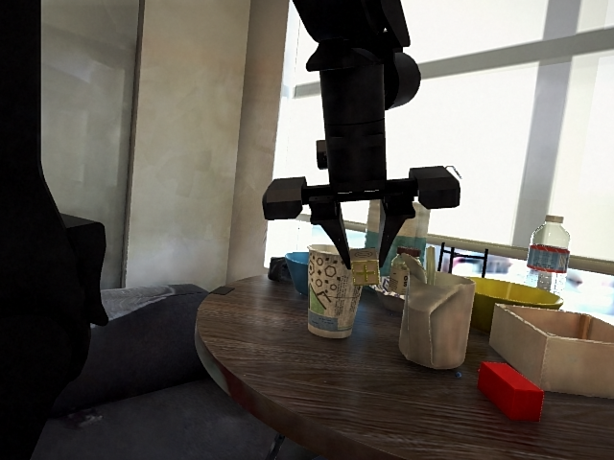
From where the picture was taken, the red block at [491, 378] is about 0.377 m away.
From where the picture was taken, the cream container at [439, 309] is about 0.426 m away.
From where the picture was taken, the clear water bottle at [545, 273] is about 0.650 m away.
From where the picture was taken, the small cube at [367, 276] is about 0.403 m away.
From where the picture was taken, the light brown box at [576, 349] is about 0.403 m away.
